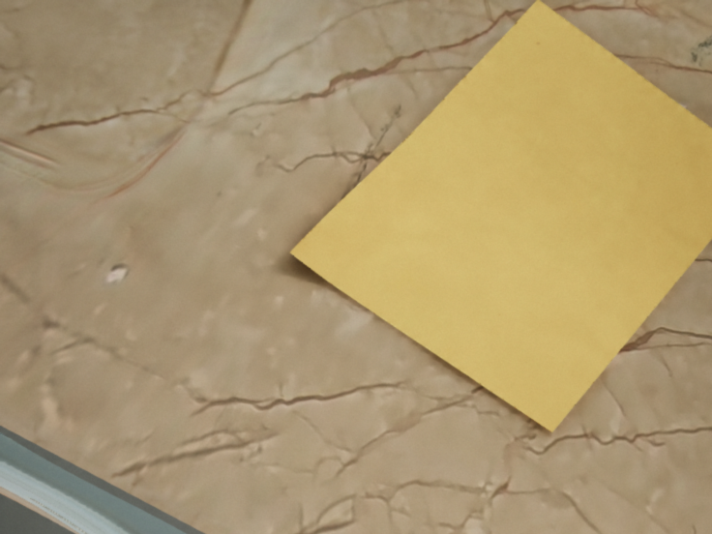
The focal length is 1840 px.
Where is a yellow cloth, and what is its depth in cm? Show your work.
Position in the image: (602, 168)
Edges: (420, 344), (640, 75)
Span in pixels = √((640 − 420)² + (344 − 75)²) = 348 px
Actual span ≈ 17.0 cm
Depth = focal length × actual span / span in pixels = 1840 × 17.0 / 348 = 89.9 cm
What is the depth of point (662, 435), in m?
0.866
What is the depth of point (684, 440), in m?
0.866
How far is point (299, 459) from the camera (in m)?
0.870
